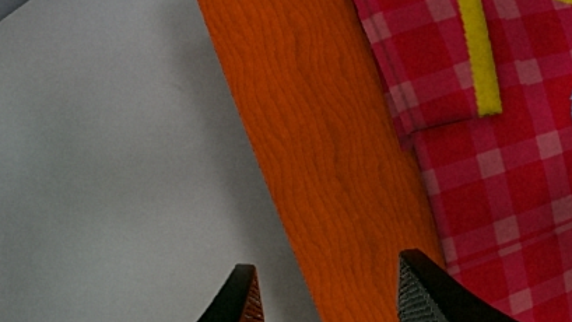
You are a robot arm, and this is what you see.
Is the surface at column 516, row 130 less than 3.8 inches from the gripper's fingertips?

no

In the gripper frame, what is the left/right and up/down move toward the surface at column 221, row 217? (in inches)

left 3 inches; down 3 inches

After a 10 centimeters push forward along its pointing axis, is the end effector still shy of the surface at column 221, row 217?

yes

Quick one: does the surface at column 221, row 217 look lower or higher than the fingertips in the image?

higher

